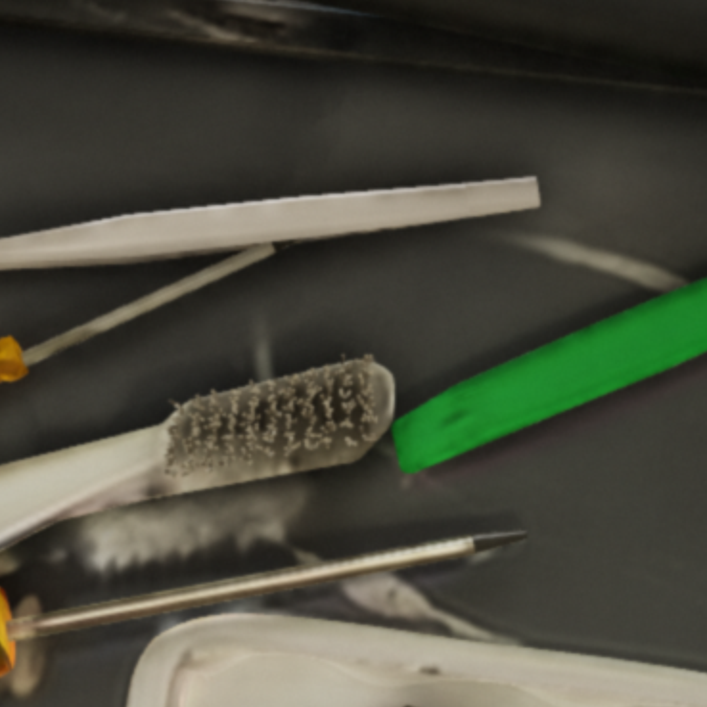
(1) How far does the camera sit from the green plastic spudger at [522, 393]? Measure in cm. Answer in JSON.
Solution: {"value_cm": 25.0}
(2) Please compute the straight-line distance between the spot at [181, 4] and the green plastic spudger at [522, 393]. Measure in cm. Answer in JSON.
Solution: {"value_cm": 8.4}
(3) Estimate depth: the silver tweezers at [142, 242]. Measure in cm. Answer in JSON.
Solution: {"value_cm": 24.4}
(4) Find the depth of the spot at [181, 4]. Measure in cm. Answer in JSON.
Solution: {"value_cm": 24.7}
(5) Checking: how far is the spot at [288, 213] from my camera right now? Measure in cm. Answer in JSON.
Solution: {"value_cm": 24.8}
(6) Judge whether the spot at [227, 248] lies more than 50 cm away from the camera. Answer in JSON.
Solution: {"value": false}
